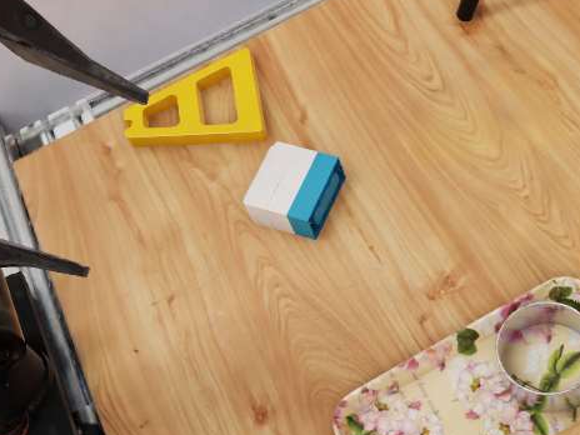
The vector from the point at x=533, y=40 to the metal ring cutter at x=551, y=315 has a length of 27 cm.
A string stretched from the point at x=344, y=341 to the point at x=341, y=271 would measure 6 cm.
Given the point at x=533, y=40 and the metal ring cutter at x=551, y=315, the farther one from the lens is the point at x=533, y=40.
